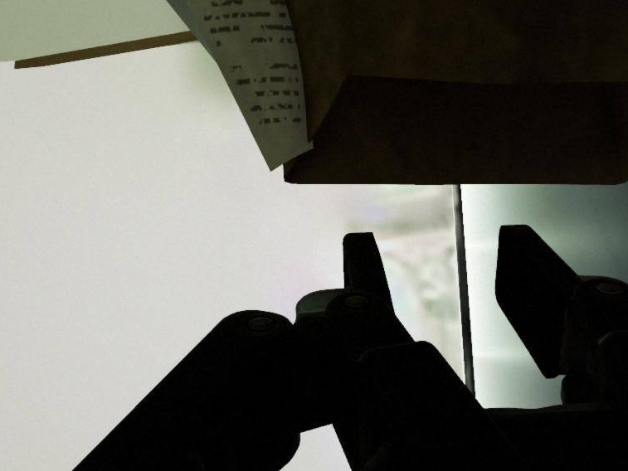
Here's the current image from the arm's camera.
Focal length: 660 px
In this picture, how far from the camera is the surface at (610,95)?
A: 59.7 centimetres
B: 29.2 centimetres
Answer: B: 29.2 centimetres
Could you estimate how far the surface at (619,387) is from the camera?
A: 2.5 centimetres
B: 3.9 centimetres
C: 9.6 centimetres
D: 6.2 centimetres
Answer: C: 9.6 centimetres
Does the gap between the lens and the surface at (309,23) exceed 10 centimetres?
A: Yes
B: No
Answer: A: Yes
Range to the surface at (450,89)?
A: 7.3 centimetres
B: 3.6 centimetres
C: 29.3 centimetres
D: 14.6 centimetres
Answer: C: 29.3 centimetres
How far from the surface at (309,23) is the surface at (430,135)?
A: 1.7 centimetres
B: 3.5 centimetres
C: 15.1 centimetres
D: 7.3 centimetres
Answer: D: 7.3 centimetres
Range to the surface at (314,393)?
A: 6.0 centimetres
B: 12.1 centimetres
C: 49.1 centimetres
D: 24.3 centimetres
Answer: B: 12.1 centimetres
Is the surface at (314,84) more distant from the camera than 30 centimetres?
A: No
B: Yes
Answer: A: No
